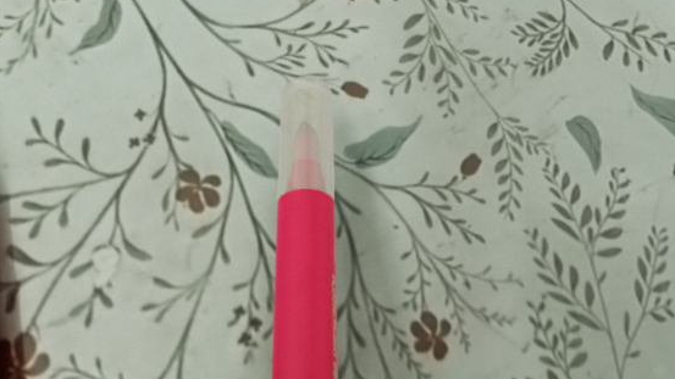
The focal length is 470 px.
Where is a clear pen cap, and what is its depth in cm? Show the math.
Location: (298, 116)
Edges: (279, 138), (333, 138)
Span in the image = 333 - 279 = 54 px
Real span ≈ 1.4 cm
Depth = focal length * real span / span in the image = 470 * 1.4 / 54 = 12.2 cm
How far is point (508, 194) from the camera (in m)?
0.167
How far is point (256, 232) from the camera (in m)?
0.155
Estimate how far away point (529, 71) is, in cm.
18.1
